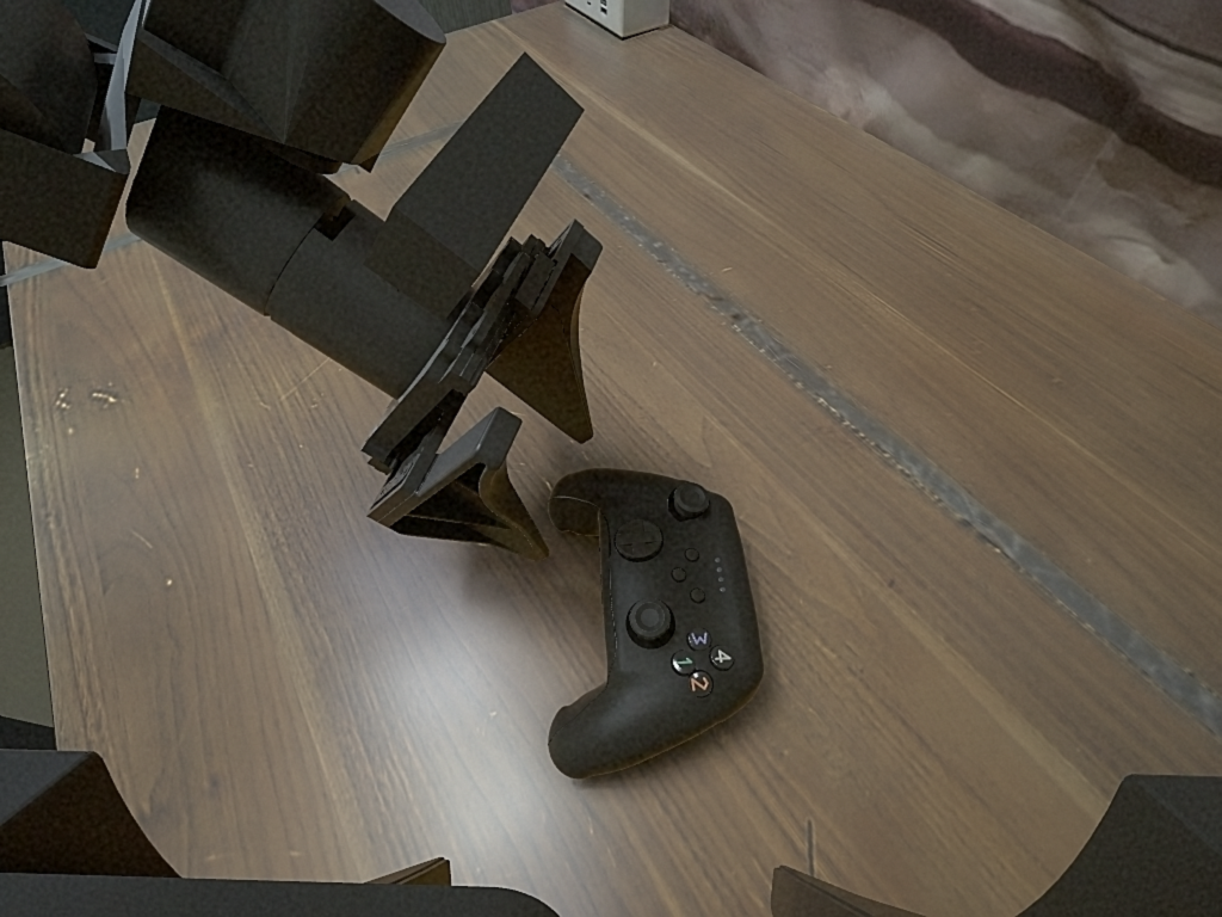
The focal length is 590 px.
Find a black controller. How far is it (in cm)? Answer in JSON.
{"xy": [686, 546], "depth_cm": 29.1}
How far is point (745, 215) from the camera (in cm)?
51.3
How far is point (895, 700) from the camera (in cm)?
29.2
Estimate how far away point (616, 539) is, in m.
0.291
